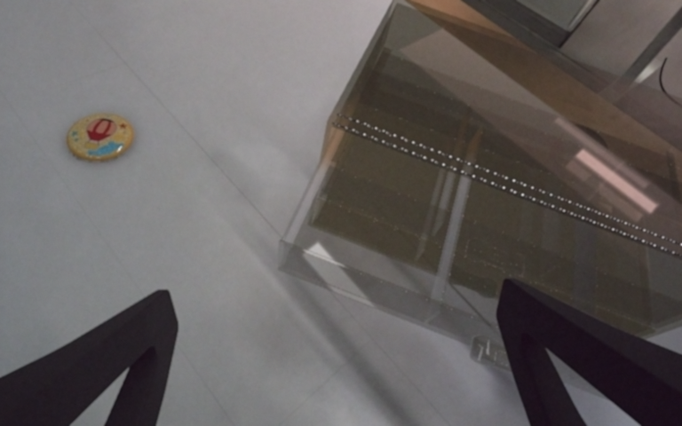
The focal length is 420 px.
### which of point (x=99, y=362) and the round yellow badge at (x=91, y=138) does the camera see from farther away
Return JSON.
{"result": "round yellow badge at (x=91, y=138)"}

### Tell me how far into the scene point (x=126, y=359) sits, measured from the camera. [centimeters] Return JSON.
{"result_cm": 8.7}

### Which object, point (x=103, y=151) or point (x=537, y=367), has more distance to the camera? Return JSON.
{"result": "point (x=103, y=151)"}

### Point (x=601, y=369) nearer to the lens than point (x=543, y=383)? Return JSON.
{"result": true}

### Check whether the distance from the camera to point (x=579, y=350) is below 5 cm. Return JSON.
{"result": false}

